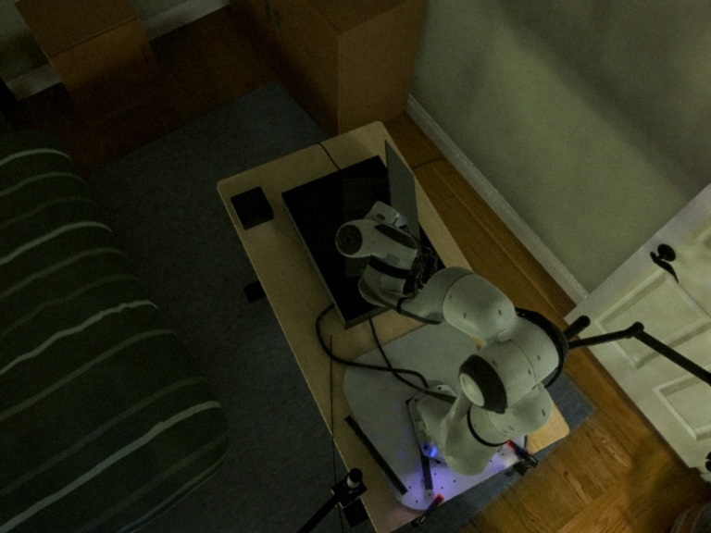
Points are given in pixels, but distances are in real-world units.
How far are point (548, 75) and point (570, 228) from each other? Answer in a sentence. I get 2 feet.
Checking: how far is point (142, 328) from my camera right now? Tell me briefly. Maybe 8 feet.
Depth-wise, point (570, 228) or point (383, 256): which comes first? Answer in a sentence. Point (383, 256) is closest.
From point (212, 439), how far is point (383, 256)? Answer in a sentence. It comes to 4 feet.
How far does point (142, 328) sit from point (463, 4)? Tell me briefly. Around 6 feet, point to point.
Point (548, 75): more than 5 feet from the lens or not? Yes
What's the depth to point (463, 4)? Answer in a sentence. That's 8 feet.
